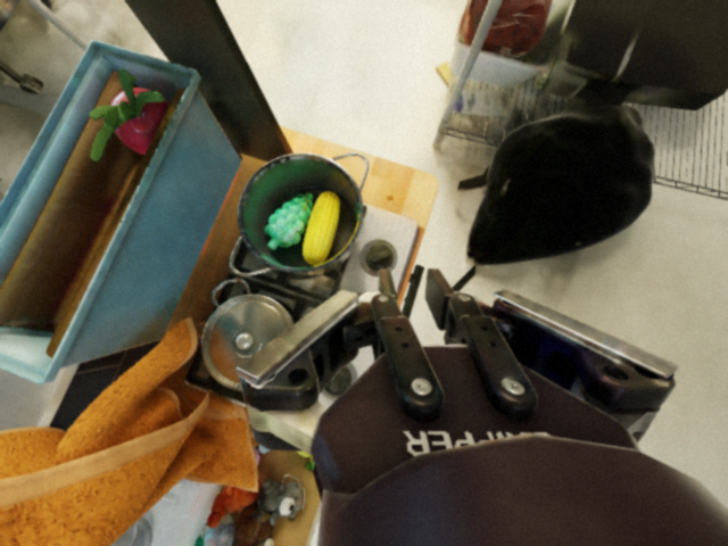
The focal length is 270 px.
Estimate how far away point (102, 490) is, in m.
0.20
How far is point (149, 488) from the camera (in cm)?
21.9
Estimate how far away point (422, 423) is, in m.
0.07
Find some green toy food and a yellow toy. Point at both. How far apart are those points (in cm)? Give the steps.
Green toy food: at (287, 233), depth: about 30.5 cm
Yellow toy: at (316, 239), depth: about 30.6 cm
Offset in the image plane: about 3.3 cm
Depth offset = 30.6 - 30.5 = 0.1 cm
Straight-line distance = sqrt(offset in the image plane^2 + depth offset^2) = sqrt(3.3^2 + 0.1^2) = 3.3 cm
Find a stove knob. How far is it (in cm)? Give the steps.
Position in the image: (383, 259)
Edge pixels: (366, 261), (392, 253)
Span in pixels = sqrt((392 - 366)^2 + (261 - 253)^2) = 27 px
Real span: about 3.5 cm
Distance = focal length * real span / span in pixels = 270 * 3.5 / 27 = 35.0 cm
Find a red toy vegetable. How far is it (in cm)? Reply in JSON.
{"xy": [143, 112], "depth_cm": 22.4}
